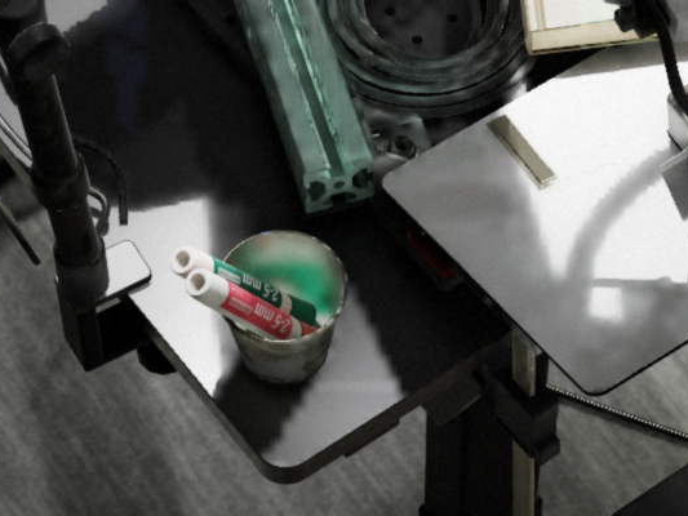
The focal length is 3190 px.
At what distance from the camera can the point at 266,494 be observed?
9.168 feet

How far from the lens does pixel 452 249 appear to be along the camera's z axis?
1.697m

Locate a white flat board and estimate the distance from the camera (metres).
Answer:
(568,259), 1.681 metres

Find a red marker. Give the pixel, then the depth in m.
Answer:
(245, 315), 1.638 m

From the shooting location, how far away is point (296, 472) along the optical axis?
1684 mm

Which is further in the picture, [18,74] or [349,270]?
[349,270]

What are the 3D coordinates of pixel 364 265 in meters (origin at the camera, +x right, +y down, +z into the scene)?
(0.011, 0.004, 1.747)

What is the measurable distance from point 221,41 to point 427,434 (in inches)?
21.46

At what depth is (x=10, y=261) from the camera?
293.7 cm

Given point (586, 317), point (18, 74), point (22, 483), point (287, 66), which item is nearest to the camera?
point (18, 74)

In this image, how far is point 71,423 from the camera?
9.316 feet

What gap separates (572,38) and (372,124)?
12.1cm

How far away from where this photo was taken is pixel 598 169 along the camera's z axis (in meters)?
1.722

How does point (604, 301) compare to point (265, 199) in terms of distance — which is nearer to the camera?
point (604, 301)

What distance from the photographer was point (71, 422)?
284.0cm

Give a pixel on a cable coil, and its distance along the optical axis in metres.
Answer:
[395,61], 1.795 metres

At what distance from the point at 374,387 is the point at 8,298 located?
125.3 centimetres

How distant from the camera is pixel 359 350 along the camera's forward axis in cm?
171.7

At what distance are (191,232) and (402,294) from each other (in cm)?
12.3

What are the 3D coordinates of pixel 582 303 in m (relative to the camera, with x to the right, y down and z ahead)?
(0.124, 0.024, 1.659)
